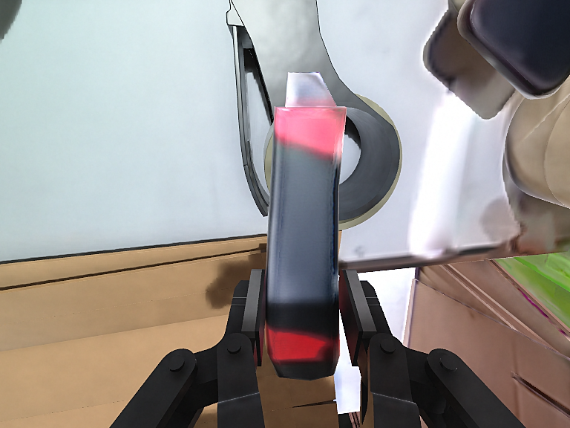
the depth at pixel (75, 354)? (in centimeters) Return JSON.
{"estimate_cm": 30.8}
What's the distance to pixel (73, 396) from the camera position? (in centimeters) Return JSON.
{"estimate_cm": 32.8}
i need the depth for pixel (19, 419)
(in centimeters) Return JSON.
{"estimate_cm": 33.3}
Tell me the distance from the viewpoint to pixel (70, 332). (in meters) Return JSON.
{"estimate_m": 0.287}
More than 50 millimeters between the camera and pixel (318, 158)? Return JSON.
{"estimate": true}
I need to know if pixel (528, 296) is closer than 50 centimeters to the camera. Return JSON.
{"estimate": true}
